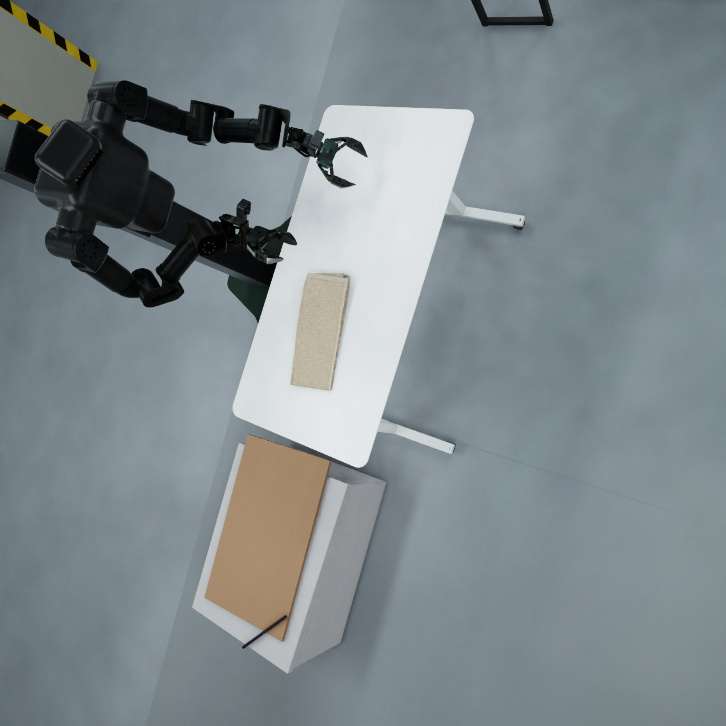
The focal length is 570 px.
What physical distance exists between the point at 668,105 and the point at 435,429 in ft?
5.312

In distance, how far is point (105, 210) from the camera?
1.660 metres

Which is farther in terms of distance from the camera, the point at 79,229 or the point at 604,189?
the point at 604,189

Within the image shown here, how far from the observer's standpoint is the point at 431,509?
250.8cm

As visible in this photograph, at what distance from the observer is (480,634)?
2.330 m

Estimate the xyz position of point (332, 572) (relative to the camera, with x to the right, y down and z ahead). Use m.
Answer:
(-0.126, 0.868, 2.381)

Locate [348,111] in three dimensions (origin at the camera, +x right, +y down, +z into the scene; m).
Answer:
(-0.052, -0.903, 2.063)

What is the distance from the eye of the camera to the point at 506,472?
238.0cm

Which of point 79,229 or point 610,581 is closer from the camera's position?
point 79,229

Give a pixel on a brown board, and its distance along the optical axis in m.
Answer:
(243, 575), 2.424 m

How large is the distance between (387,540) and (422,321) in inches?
39.66

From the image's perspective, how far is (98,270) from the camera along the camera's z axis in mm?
1727

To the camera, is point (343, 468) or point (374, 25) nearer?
point (343, 468)

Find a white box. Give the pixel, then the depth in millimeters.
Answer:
(332,596), 2434 millimeters

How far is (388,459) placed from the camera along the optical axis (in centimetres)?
264.3

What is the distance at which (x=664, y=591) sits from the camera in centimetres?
205.3

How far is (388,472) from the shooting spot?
103.66 inches

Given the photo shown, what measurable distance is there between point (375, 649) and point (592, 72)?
8.778 feet

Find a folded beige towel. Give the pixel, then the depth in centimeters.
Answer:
[308,364], 195.8 centimeters

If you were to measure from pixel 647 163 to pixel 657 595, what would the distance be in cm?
165.1
